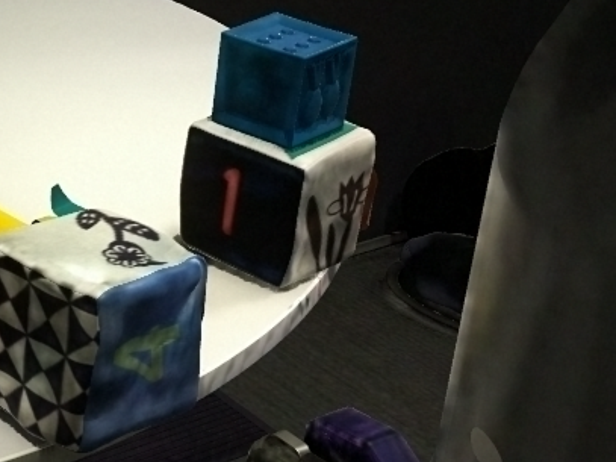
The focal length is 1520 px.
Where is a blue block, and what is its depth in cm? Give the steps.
Location: (285, 64)
Edges: (216, 69), (349, 92)
Span in pixels = sqrt((349 - 216)^2 + (92 - 69)^2) = 135 px
True span ≈ 7.7 cm
Depth = focal length * true span / span in pixels = 1520 * 7.7 / 135 = 86.7 cm
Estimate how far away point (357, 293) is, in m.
2.50
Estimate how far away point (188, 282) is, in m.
0.68
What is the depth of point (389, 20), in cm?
242.8
